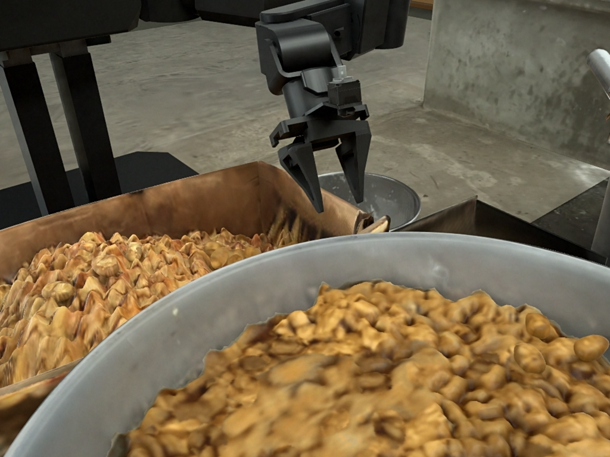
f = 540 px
Input: Who's closer to the camera, pixel (75, 418) or the fried snack at (533, 326)?
Output: pixel (75, 418)
Input: how far is it pixel (153, 447) to the fried snack at (533, 326)
Output: about 365 mm
Input: For this image, is the camera closer to pixel (313, 96) or not, when compared with pixel (360, 50)?
Output: yep
Input: How much is the distance from pixel (377, 191) to pixel (288, 13)?
Output: about 752 mm
Input: What is the direct line distance between pixel (271, 60) and pixel (75, 418)?
Output: about 398 mm
Input: Range to pixel (153, 447)?
Output: about 421 mm
